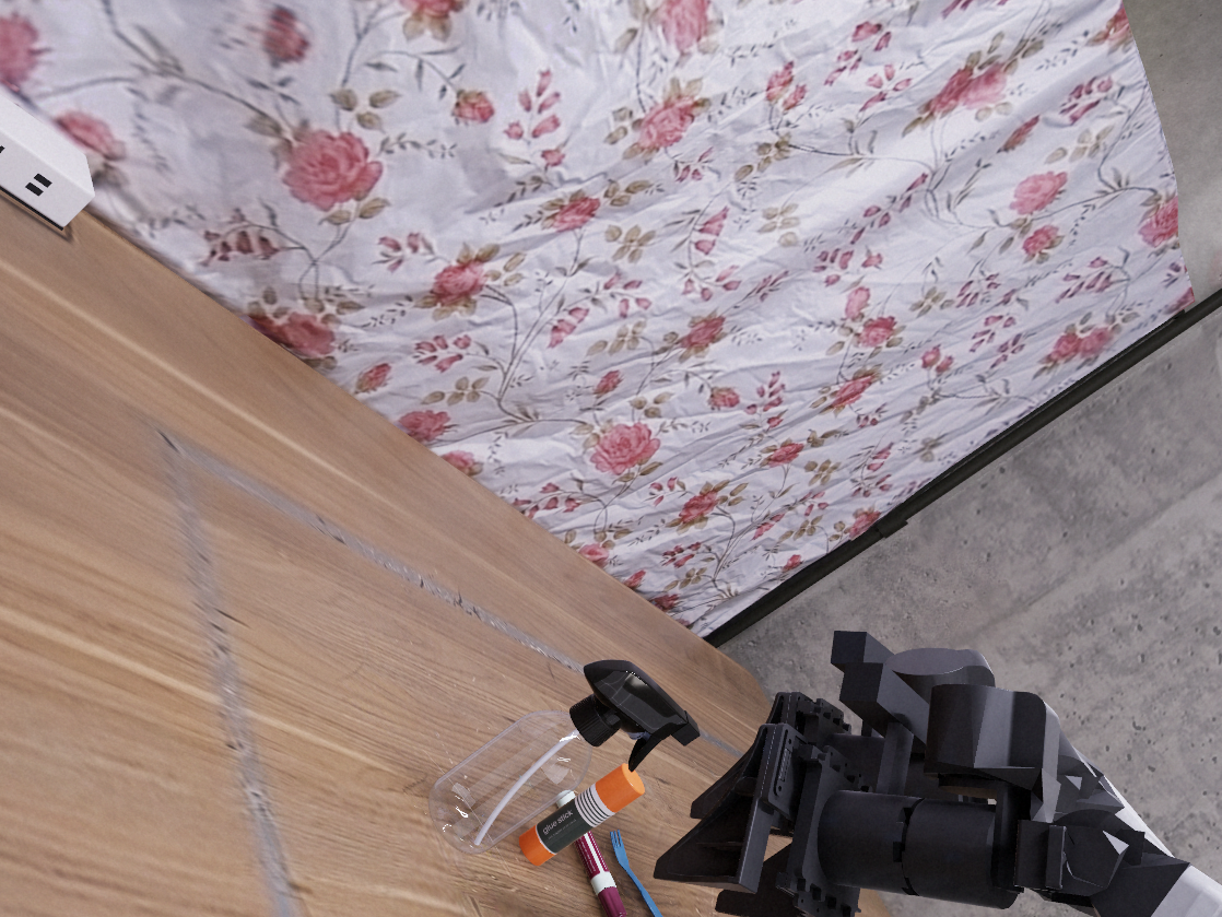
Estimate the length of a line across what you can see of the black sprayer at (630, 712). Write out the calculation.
True size ≈ 5.8 cm
Edges: (598, 746), (657, 684)
Size in the image = √((657 − 598)² + (746 − 684)²) = 86 px
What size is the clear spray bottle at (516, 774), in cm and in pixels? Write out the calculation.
True size ≈ 11.8 cm
Edges: (438, 830), (578, 732)
Size in the image = √((578 − 438)² + (830 − 732)²) = 171 px
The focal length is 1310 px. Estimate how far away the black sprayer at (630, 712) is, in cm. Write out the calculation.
Distance = focal length × true size ÷ size in the image = 1310 × 5.8 ÷ 86 = 88.3 cm
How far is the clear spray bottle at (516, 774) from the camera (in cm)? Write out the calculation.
Distance = focal length × true size ÷ size in the image = 1310 × 11.8 ÷ 171 = 90.4 cm
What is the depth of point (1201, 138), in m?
1.92
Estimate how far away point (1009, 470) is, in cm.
193.6
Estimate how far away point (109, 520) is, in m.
0.82
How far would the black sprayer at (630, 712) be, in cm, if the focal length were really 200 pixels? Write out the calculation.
Distance = focal length × true size ÷ size in the image = 200 × 5.8 ÷ 86 = 13.5 cm
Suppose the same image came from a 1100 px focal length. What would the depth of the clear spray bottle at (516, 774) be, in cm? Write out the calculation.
Distance = focal length × true size ÷ size in the image = 1100 × 11.8 ÷ 171 = 75.9 cm
